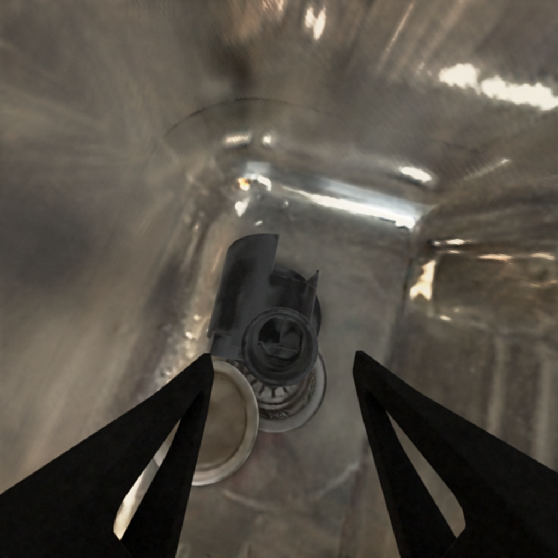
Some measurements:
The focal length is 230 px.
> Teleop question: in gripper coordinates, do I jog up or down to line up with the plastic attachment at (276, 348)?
Down.
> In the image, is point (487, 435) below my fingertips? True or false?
True.
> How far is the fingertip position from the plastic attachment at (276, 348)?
4.9 centimeters.
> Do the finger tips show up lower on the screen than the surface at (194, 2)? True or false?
True.
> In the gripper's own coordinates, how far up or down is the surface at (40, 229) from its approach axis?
Up 5.3 centimeters.
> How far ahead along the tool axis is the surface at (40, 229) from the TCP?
3.4 centimeters.
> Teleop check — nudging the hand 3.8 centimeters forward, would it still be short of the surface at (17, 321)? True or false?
False.
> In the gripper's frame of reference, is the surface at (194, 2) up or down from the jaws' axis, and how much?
Up 15.7 centimeters.
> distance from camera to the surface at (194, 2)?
12.1 centimeters.
